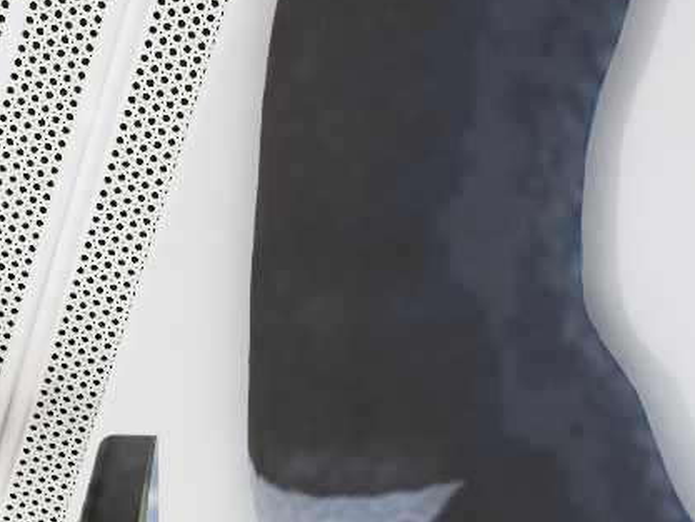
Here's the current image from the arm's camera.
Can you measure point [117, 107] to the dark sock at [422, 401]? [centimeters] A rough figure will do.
21

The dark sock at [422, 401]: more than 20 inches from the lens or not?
No

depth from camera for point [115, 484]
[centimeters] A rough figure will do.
14

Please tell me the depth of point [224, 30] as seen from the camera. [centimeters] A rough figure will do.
26

